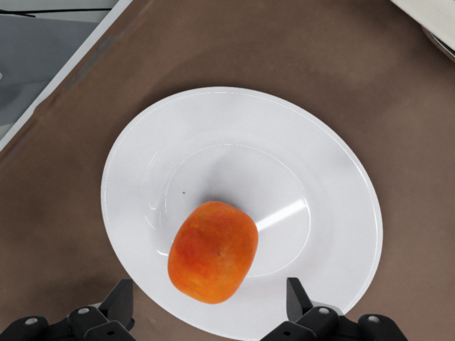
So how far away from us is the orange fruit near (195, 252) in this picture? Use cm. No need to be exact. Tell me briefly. From the lens, the orange fruit near (195, 252) is about 22 cm away.
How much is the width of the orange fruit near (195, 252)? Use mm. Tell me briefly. The true width of the orange fruit near (195, 252) is 57 mm.
